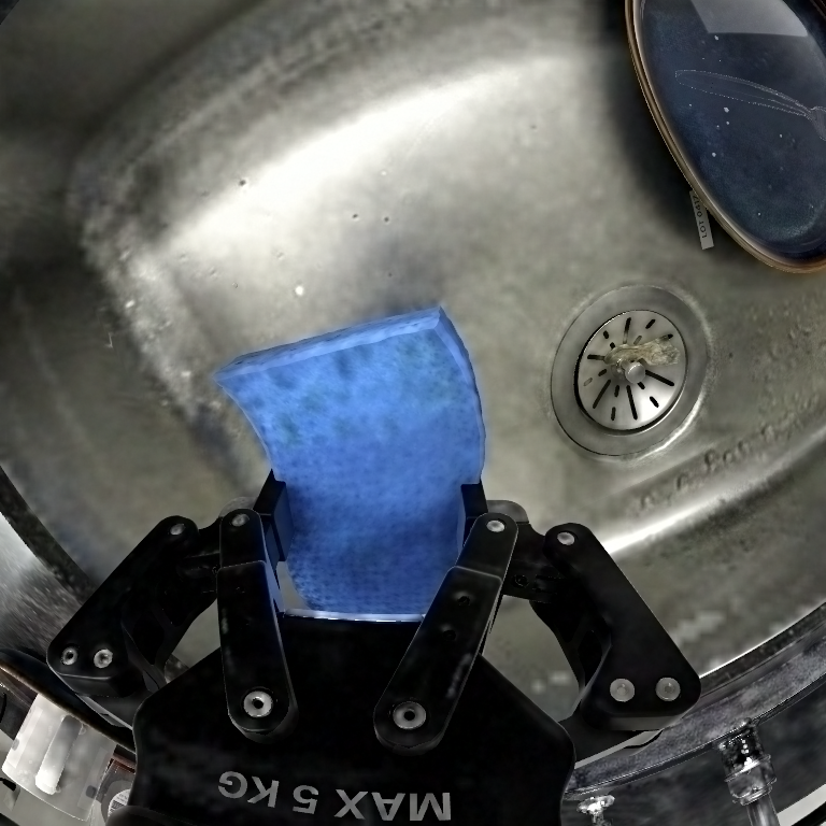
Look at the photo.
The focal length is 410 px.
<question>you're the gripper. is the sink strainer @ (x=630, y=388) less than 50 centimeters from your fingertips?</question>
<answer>Yes.</answer>
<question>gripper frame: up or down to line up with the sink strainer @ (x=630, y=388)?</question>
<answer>Down.</answer>
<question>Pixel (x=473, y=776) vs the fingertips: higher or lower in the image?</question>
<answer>Lower.</answer>
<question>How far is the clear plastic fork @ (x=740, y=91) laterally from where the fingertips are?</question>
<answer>Right 18.8 centimeters.</answer>
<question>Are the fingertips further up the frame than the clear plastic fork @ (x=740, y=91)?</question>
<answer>No.</answer>
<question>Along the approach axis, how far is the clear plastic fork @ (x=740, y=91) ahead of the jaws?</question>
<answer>~5.2 centimeters.</answer>
